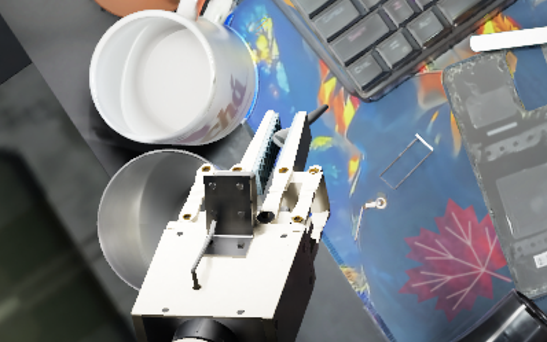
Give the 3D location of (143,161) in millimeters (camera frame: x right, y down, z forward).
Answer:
(-81, -6, 2483)

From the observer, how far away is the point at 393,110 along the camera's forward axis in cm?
257.0

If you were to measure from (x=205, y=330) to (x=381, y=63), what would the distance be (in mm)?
418

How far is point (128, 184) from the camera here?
2502mm

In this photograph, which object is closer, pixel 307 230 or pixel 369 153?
pixel 307 230

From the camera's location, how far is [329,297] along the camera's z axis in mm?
2581

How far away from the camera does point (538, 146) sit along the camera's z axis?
2547 millimetres

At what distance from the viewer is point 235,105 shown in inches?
100.50

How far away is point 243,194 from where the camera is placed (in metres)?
2.222

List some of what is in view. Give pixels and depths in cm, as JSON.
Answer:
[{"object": "white mug", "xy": [161, 77], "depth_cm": 260.2}]

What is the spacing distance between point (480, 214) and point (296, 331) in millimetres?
367

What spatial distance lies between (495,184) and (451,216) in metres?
0.035

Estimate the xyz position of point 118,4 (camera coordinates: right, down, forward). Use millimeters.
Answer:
(-101, -108, 2601)

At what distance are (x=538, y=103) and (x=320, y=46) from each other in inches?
5.77

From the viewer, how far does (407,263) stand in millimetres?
2567

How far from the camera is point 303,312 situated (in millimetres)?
2228
